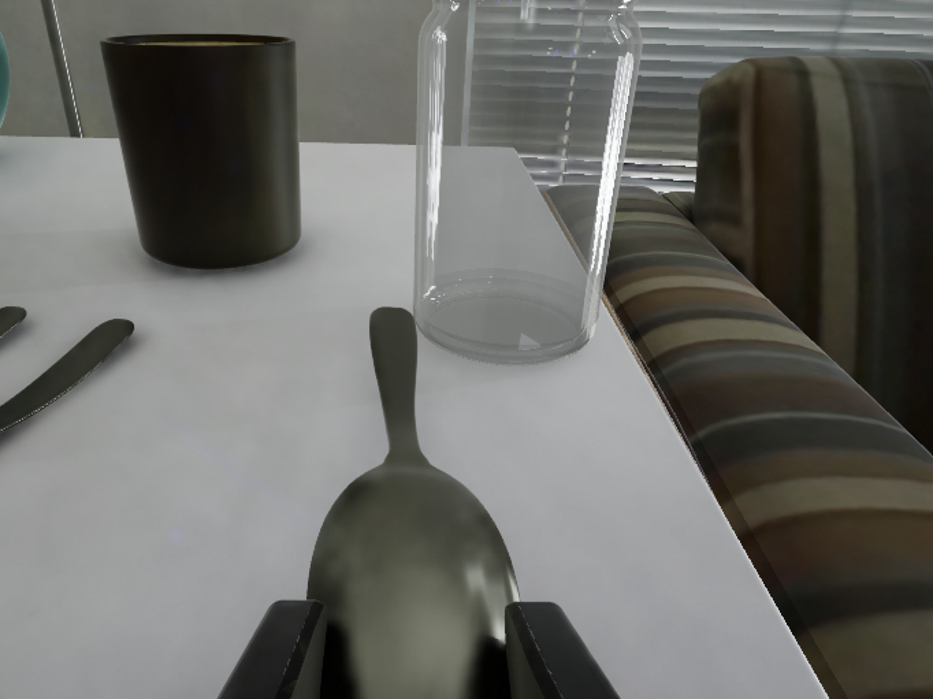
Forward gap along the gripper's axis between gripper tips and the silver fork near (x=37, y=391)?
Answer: 0.133m
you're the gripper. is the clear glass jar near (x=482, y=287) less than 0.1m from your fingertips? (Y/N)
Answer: N
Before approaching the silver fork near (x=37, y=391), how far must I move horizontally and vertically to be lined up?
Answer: 0.125m to the left; 0.032m up
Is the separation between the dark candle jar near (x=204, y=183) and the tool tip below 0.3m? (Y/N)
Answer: Y
